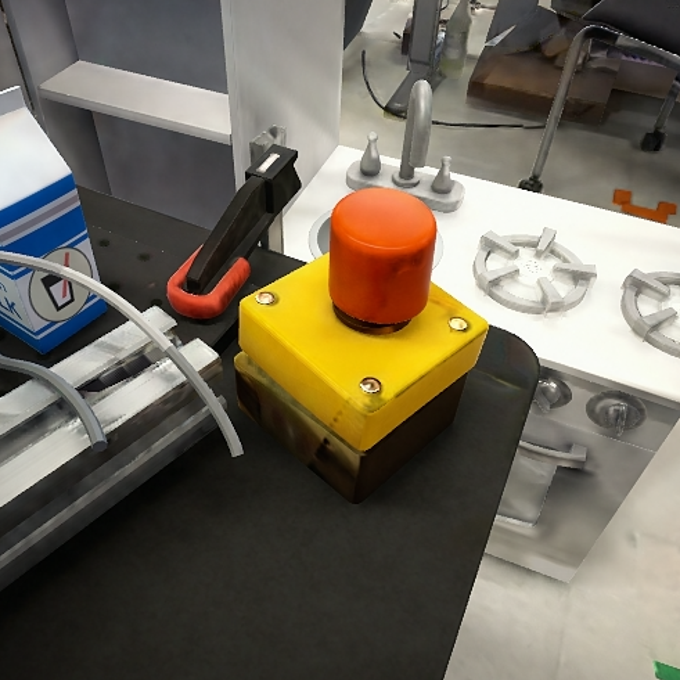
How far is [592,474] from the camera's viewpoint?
79.0 cm

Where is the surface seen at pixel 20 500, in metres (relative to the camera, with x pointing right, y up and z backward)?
(-0.099, -0.050, -0.206)

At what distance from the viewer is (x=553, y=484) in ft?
2.719

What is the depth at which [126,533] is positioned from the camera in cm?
25.8

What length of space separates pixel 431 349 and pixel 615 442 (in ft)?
1.876

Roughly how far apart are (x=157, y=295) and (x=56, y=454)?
131mm

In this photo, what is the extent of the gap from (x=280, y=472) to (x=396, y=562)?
0.061 m

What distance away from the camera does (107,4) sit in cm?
70.6

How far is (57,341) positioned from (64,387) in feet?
0.279

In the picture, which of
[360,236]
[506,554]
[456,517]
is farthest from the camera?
[506,554]

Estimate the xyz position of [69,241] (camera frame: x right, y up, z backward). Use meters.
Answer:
(-0.114, 0.042, -0.283)

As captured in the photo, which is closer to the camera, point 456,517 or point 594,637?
point 456,517

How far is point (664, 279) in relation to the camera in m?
0.775

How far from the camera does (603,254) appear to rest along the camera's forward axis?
816 mm

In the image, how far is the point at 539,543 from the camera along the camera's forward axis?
927 mm

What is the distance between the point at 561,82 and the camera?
145.8 cm

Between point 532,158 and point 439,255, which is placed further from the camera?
point 532,158
